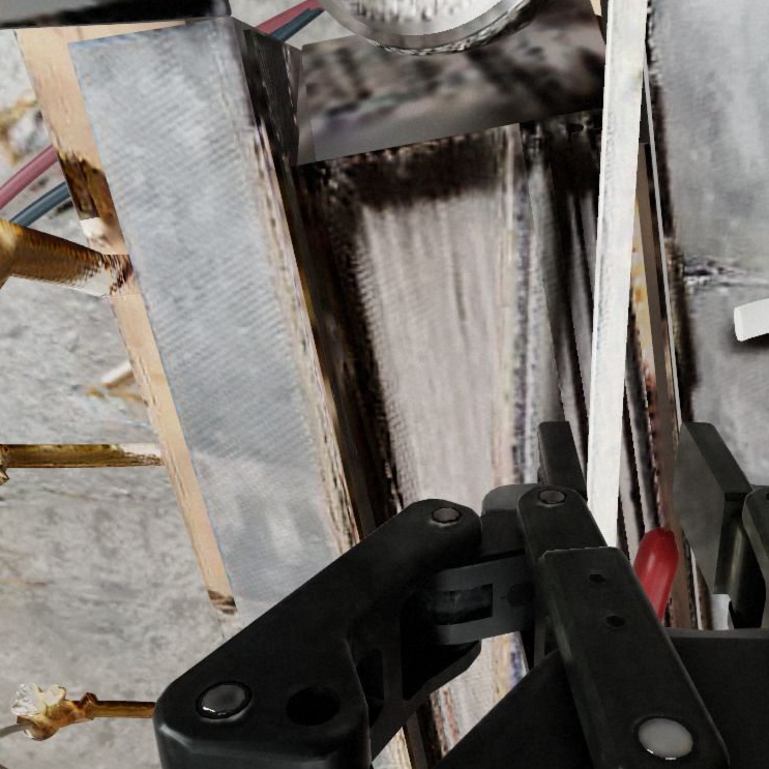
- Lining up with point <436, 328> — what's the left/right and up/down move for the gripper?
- left by 4 cm, up by 3 cm
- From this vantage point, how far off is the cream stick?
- about 16 cm
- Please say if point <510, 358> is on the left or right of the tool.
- left
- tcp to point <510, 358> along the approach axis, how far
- about 2 cm
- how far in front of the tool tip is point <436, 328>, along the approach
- about 2 cm
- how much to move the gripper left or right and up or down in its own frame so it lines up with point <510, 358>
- left by 3 cm, up by 2 cm
